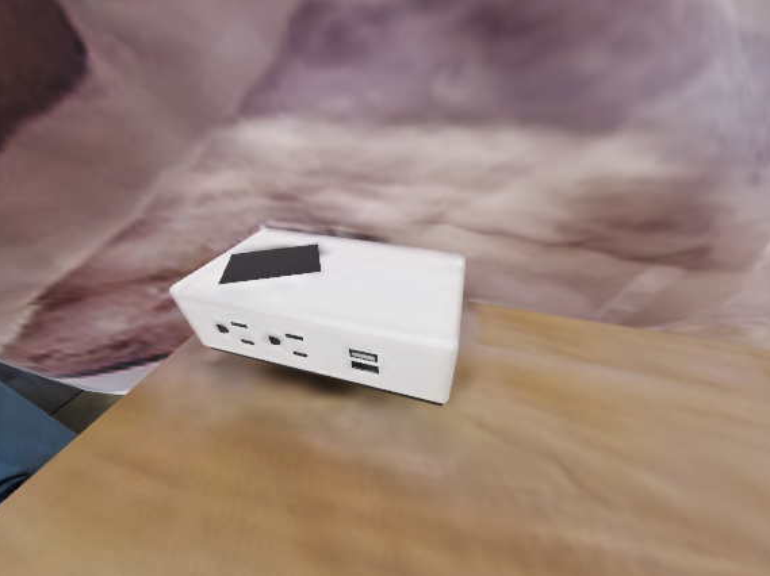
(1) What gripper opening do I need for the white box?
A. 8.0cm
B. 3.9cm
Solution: A. 8.0cm
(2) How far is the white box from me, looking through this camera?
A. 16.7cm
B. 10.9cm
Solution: B. 10.9cm
